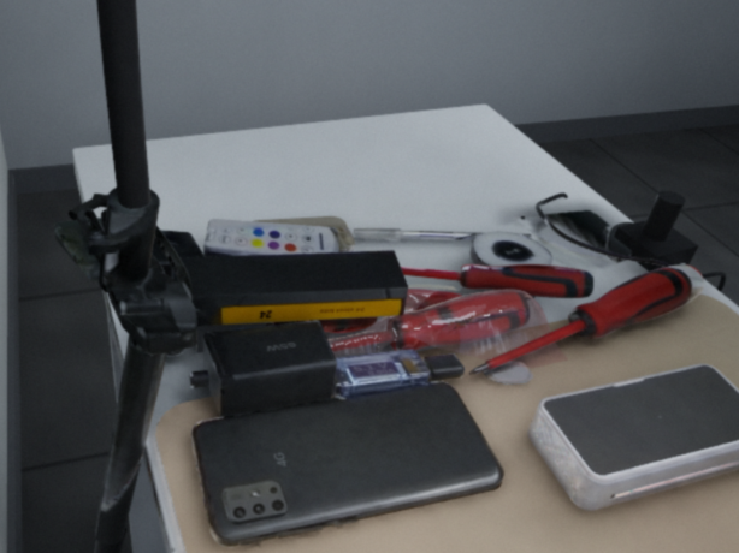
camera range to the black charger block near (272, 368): 40.9 centimetres
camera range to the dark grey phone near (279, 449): 39.7 centimetres
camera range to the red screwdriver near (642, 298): 50.4 centimetres
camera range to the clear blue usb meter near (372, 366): 44.6 centimetres
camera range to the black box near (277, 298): 44.1 centimetres
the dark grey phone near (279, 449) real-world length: 16.4 centimetres
